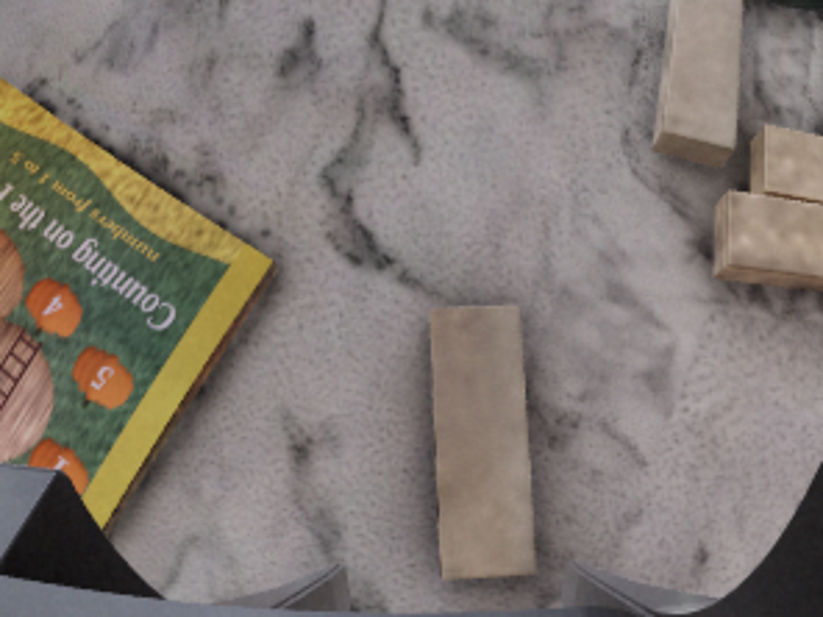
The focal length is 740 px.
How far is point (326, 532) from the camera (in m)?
0.197
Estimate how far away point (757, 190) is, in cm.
23.2
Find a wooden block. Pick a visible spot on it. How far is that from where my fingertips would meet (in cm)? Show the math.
Where the fingertips would meet: at (455, 580), depth ≈ 14.6 cm
Wooden block: at (476, 476), depth ≈ 19.0 cm
Forward = object depth - fingertip depth = 19.0 - 14.6 = 4.4 cm
Right of the fingertips ≈ 0.5 cm
Down from the fingertips ≈ -0.9 cm
Distance = sqrt(forward^2 + right^2 + down^2) = sqrt(4.4^2 + 0.5^2 + (-0.9)^2) = 4.5 cm
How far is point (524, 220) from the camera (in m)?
0.234
